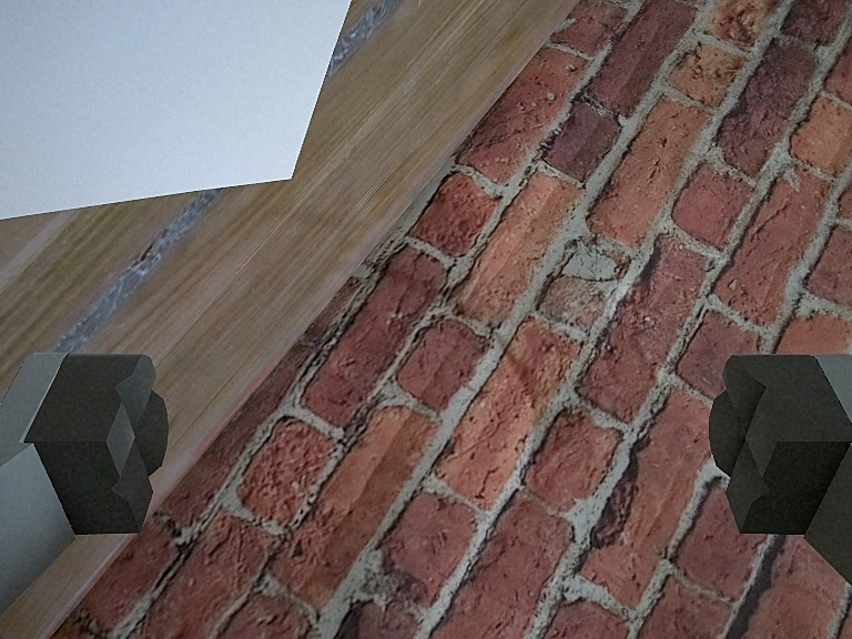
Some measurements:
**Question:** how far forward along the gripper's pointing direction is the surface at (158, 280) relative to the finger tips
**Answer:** Estimated 0.317 metres.

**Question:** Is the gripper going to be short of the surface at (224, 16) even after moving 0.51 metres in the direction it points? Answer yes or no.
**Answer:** no

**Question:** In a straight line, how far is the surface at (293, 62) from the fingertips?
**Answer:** My estimate: 0.262 metres.

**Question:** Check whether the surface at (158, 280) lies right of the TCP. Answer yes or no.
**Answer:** no

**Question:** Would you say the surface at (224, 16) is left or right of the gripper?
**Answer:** The answer is left.

